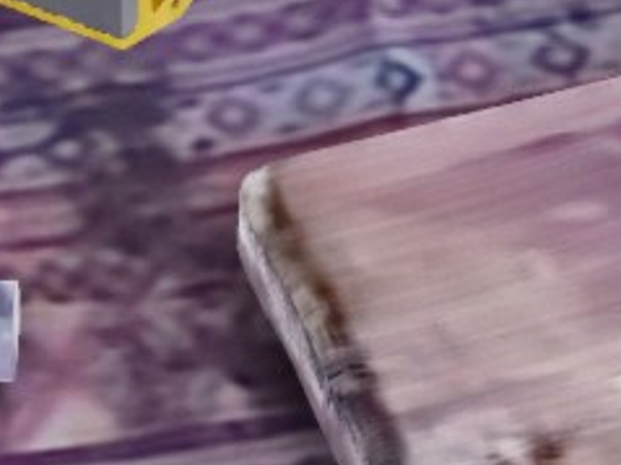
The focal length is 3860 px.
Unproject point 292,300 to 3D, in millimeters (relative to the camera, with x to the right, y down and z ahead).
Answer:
(-4, 14, 801)

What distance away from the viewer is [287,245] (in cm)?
80.8

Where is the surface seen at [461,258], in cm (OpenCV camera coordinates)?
(3.1, 0.5, 80.8)

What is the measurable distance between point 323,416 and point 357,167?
0.188ft

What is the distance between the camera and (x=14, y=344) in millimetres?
809

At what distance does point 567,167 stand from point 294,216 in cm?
6.0

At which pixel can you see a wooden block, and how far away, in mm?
(562, 331), 796 mm

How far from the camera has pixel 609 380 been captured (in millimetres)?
788

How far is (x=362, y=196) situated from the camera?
0.818 metres

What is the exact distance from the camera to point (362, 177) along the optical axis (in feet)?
2.695

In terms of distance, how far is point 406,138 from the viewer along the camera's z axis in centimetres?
82.9

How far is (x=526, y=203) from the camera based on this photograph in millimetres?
818

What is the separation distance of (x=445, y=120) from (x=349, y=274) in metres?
0.048

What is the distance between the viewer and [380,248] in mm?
809
